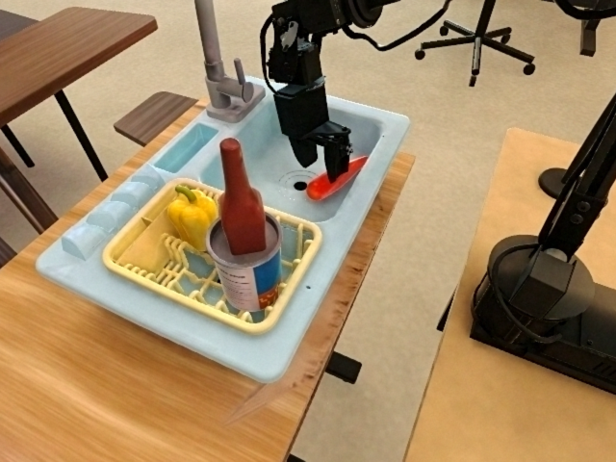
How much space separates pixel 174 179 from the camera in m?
0.44

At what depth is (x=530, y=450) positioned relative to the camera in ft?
1.23

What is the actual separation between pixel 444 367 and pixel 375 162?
0.799 ft

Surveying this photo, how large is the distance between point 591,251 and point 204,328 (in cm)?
50.9

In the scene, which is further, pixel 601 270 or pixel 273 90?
pixel 601 270

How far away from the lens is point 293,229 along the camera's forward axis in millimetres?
409

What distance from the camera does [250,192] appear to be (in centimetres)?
30.7

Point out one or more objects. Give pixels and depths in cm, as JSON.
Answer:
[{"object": "brown bottle", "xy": [239, 202], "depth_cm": 30.3}, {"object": "yellow dish rack", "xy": [140, 255], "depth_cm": 39.1}, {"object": "gray faucet spout", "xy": [211, 44], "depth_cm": 46.7}, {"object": "gray faucet handle", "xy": [248, 87], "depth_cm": 49.6}]

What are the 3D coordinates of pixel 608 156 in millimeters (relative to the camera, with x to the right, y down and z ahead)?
(220, -55, 285)

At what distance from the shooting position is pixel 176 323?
0.34m

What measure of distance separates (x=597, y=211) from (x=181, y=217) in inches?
14.16

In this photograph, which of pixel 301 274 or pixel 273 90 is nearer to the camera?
pixel 301 274

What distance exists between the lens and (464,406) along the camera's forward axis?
1.317 feet

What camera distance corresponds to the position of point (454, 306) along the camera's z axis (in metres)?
0.47

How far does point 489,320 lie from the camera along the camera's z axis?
1.403 ft

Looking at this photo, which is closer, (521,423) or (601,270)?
(521,423)

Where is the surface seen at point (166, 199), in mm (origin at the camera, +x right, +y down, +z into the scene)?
(-151, -34, 432)

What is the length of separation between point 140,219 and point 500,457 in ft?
1.37
